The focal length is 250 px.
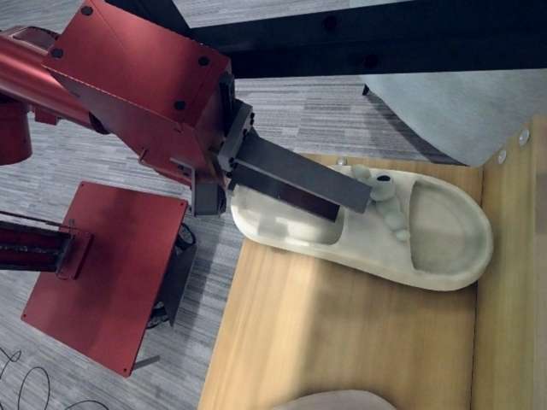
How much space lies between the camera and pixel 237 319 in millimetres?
277

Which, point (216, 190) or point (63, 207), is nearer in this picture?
point (216, 190)

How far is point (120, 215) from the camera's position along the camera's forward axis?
0.948 metres

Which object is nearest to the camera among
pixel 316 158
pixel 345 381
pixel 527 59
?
pixel 527 59

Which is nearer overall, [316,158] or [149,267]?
[316,158]

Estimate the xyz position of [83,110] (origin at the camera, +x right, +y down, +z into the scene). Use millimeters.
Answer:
(-132, -66, 177)

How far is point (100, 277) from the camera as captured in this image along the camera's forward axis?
0.892 metres

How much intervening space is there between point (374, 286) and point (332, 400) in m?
0.104

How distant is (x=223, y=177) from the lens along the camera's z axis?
19.4 cm

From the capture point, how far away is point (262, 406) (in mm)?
245

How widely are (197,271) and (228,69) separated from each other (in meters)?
1.054

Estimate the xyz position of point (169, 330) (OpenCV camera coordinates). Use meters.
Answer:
(-0.423, 0.513, 1.035)

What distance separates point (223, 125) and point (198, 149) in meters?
0.025

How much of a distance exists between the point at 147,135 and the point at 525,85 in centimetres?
61.4

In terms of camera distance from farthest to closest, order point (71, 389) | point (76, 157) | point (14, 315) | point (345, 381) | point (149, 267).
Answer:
point (76, 157) → point (14, 315) → point (71, 389) → point (149, 267) → point (345, 381)

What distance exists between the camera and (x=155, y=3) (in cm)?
15.3

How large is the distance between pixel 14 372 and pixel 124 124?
1785mm

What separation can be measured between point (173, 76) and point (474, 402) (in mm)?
306

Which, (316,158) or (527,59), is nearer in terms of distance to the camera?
(527,59)

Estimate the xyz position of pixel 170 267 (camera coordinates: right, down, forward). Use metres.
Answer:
(-0.395, 0.241, 0.975)

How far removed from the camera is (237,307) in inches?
11.07

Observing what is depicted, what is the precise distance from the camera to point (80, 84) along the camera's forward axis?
0.382 ft

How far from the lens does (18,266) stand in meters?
0.788
